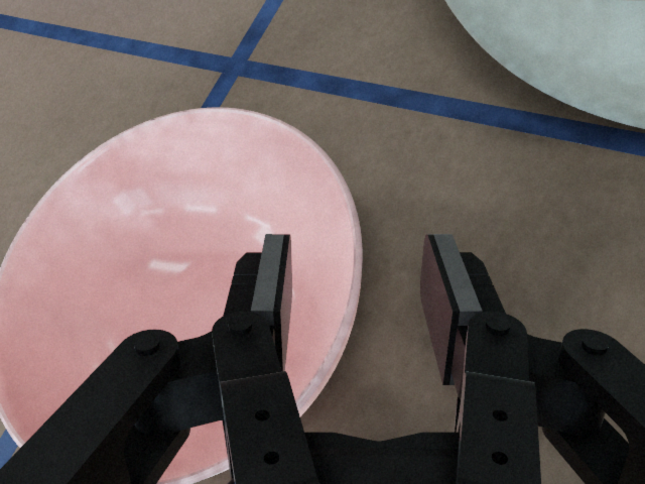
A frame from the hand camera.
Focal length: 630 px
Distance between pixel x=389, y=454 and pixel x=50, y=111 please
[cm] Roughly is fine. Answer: 31 cm
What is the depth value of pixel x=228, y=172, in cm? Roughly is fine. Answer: 25 cm
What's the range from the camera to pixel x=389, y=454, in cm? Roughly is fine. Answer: 10 cm
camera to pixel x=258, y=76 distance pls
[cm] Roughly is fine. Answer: 31 cm
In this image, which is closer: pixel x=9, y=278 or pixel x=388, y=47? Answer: pixel x=9, y=278
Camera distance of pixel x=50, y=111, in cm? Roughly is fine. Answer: 35 cm
